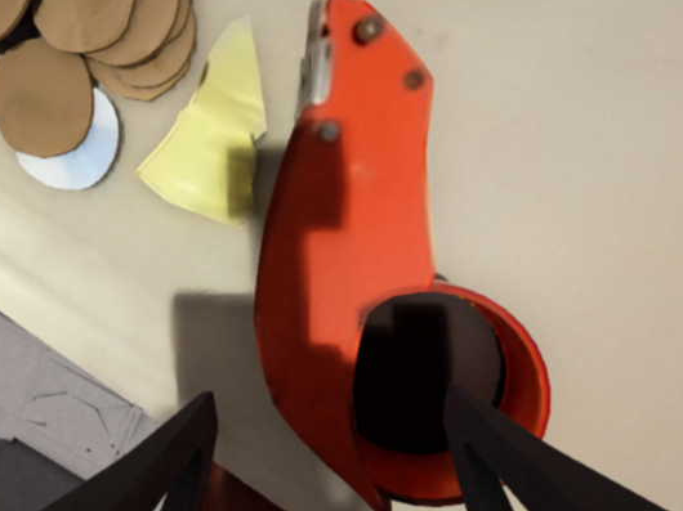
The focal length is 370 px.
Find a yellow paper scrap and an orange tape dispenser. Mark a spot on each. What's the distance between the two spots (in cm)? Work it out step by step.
Yellow paper scrap: pixel (219, 112), depth ≈ 16.4 cm
Orange tape dispenser: pixel (351, 139), depth ≈ 11.4 cm
Gap across the image ≈ 6.1 cm
Depth gap = 16.4 - 11.4 = 5.0 cm
Total distance = sqrt(gap across the image^2 + depth gap^2) = sqrt(6.1^2 + 5.0^2) = 7.9 cm
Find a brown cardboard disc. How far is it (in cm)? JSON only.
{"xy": [30, 74], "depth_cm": 17.8}
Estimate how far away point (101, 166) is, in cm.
17.9
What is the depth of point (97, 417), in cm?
40.7
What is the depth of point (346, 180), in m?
0.12
